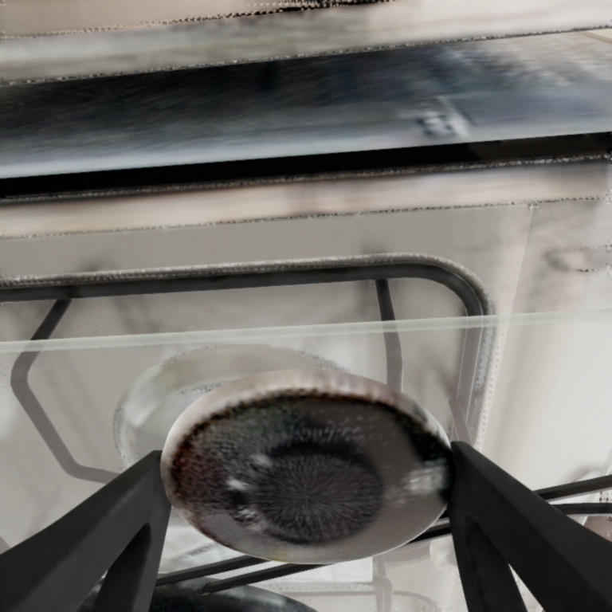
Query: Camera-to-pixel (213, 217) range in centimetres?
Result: 14.3 cm
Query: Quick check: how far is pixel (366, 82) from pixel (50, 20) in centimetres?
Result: 18.1 cm
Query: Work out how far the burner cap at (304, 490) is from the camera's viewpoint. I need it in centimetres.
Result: 10.1 cm
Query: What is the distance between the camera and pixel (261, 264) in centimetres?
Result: 15.3 cm
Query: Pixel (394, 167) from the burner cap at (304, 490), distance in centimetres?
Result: 9.1 cm
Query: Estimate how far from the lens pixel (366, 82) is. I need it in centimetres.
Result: 25.8 cm
